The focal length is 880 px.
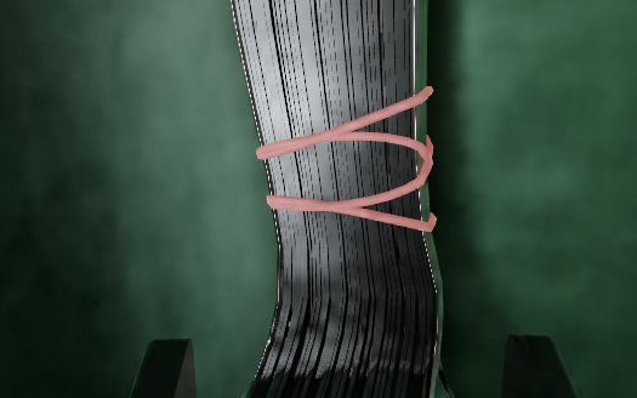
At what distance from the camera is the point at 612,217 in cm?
16.7

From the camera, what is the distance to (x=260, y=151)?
15.7cm

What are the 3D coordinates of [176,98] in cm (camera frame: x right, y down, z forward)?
(-2.9, -2.0, 17.6)

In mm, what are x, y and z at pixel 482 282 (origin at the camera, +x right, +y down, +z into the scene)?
(33, 17, 175)

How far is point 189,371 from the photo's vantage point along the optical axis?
0.441ft

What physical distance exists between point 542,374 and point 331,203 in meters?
0.05

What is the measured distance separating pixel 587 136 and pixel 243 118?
0.218ft

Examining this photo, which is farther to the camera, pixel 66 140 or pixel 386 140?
pixel 66 140

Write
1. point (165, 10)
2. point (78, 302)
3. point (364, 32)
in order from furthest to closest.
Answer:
point (78, 302), point (165, 10), point (364, 32)

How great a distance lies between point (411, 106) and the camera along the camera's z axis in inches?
5.89

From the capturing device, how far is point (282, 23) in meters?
0.15

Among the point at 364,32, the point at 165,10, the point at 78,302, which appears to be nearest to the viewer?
the point at 364,32

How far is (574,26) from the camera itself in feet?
0.52

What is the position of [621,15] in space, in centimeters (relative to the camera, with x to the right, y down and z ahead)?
(5.4, -3.3, 15.5)

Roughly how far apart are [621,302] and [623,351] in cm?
1.1

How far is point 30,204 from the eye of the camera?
7.47 inches

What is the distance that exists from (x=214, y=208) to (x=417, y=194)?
0.157 ft

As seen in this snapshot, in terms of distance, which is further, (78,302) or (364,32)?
(78,302)

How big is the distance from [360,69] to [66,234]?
79 millimetres

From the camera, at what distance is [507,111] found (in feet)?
0.54

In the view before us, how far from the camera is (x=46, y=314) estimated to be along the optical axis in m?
0.20

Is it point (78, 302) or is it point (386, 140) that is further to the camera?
point (78, 302)

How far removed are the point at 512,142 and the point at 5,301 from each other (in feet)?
0.39
